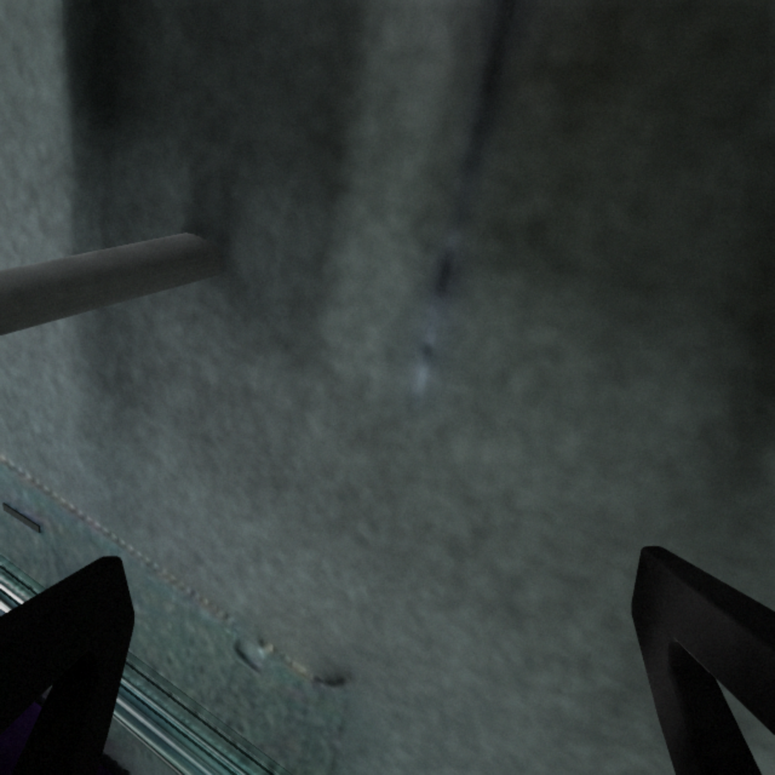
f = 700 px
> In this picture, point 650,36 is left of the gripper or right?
right
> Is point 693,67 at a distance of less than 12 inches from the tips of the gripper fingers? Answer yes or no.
No.
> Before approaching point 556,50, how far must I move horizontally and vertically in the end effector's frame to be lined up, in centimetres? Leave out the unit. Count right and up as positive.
(+11.5, +7.2)
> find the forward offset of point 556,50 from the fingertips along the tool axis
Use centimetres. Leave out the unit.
42.4
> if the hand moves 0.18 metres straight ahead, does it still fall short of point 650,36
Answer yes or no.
Yes.
